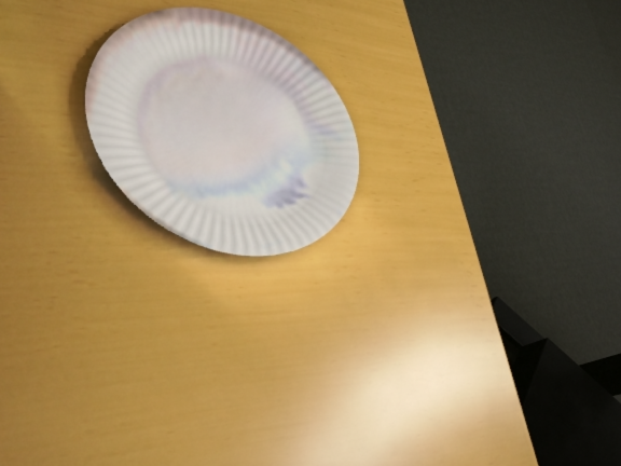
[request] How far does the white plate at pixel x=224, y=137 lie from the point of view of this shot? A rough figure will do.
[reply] 53 centimeters
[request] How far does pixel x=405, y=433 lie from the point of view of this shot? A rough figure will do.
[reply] 50 centimeters
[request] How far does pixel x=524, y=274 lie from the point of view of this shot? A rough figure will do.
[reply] 170 centimeters
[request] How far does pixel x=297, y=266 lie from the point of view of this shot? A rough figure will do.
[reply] 51 centimeters
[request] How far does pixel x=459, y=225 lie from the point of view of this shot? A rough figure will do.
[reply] 61 centimeters
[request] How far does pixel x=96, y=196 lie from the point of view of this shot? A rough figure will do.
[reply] 46 centimeters
